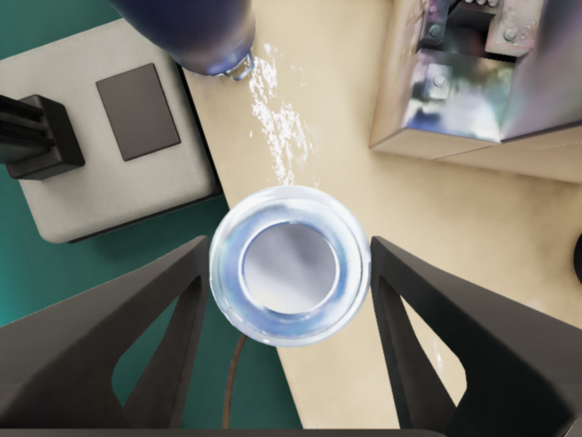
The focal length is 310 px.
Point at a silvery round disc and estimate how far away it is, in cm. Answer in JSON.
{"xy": [280, 253], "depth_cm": 11.1}
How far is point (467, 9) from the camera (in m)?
0.148
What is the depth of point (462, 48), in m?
0.163
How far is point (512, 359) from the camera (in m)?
0.044
